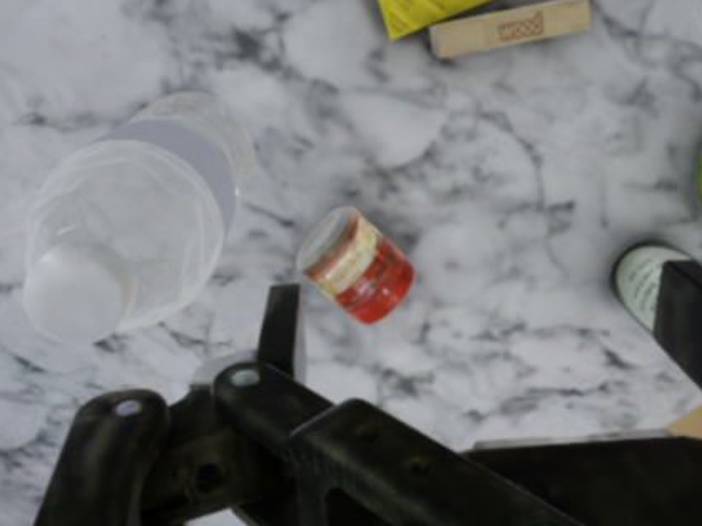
Along the camera's viewing axis, the spot at pixel (229,242) is 379 mm out.
Relative to the camera, the yellow packet @ (401,20) sits at a depth of 332 mm.
The spot at pixel (681,466) sits 88 mm from the camera.
The distance from the camera to the wooden block @ (440,35) is 318 mm.
In the comparison between the clear plastic water bottle @ (154,197) and the spot at pixel (236,77), the closer to the camera is the clear plastic water bottle @ (154,197).
The z-distance from the camera to the small jar @ (353,266) is 340 mm.
The camera sees the spot at pixel (311,74) at a depth of 347 mm.
